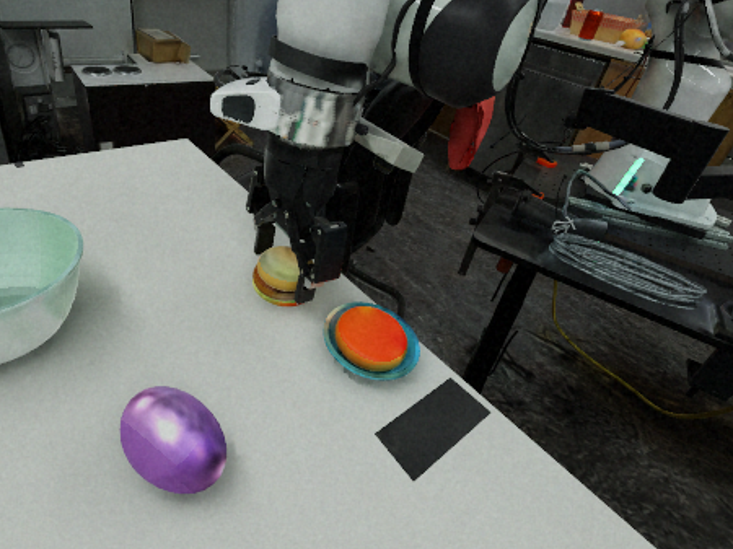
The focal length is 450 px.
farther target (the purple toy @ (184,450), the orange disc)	the orange disc
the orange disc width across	7 cm
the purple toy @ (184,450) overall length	8 cm
